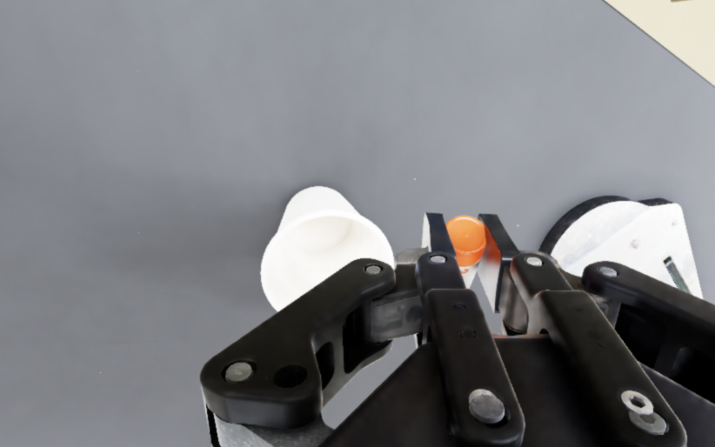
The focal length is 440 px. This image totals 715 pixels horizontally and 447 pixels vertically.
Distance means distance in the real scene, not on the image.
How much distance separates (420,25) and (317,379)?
33.4 centimetres

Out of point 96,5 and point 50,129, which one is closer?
point 96,5

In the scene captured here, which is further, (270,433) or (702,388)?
(702,388)

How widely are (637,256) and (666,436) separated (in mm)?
451

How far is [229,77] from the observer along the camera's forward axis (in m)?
0.348

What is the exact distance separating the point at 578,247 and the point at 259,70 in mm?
339

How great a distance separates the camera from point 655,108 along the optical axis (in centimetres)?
41.0

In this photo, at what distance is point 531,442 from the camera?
72mm

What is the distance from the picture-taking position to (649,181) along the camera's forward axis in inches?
17.25

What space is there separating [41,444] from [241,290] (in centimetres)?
24.2

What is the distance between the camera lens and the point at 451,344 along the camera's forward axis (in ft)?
0.284

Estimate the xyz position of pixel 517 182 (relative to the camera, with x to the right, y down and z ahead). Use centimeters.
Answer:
(15.5, -4.0, 41.6)

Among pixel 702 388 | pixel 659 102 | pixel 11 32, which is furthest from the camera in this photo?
pixel 659 102

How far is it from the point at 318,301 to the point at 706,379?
3.94 inches

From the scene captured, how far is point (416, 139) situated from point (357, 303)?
29.5 cm

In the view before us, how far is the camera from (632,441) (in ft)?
0.215

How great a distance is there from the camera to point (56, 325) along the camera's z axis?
1.307ft

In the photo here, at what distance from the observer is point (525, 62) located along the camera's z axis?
0.377 metres

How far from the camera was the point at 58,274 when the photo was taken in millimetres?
383

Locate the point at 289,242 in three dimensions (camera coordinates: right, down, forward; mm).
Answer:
(-58, 16, 388)

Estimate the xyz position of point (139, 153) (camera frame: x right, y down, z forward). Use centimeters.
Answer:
(-17.0, -5.5, 35.9)

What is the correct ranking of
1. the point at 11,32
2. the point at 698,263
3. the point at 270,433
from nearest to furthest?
the point at 270,433, the point at 11,32, the point at 698,263

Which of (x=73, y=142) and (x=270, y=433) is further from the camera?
(x=73, y=142)
